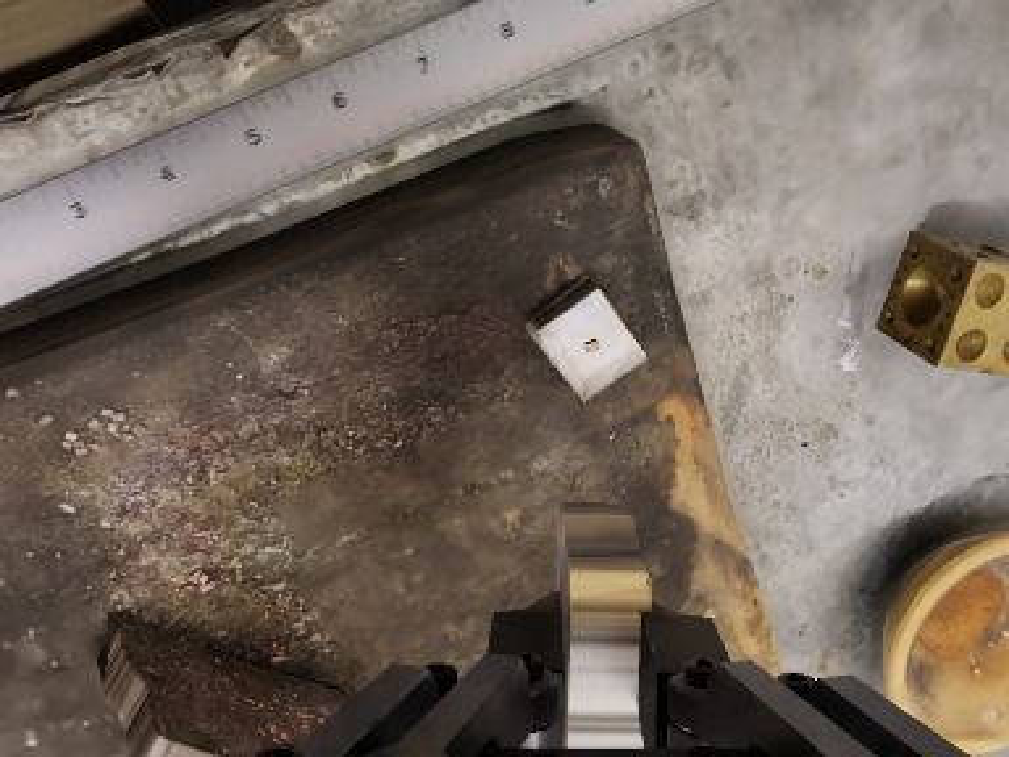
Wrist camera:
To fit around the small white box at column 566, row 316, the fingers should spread 2.3 centimeters.
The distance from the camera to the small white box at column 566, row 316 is 31.6 centimeters.
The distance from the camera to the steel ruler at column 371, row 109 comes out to 31.5 centimeters.
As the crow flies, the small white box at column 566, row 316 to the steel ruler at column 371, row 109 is 7.9 centimeters.
